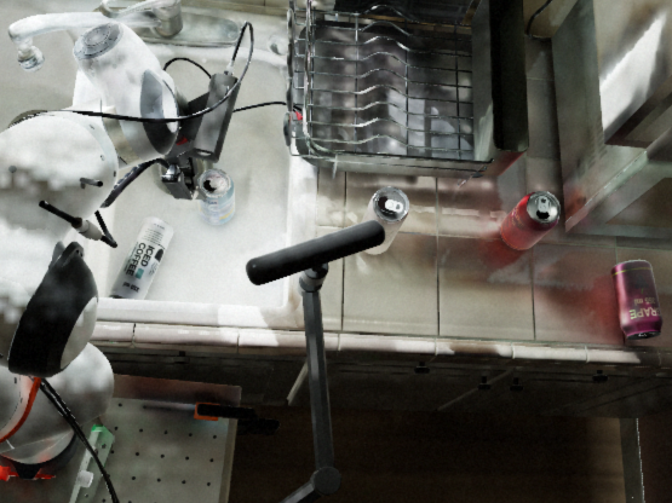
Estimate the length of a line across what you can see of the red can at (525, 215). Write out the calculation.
Real size ≈ 6.4 cm
Edges: (515, 205), (544, 234)
Size in the image = √((544 - 515)² + (234 - 205)²) = 41 px
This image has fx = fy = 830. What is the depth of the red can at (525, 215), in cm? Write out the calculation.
Distance = focal length · real size / size in the image = 830 · 6.4 / 41 = 129.6 cm
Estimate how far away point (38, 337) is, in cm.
67.5
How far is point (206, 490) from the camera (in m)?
1.35
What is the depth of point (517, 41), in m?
1.35
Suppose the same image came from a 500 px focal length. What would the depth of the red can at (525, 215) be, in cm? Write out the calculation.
Distance = focal length · real size / size in the image = 500 · 6.4 / 41 = 78.0 cm
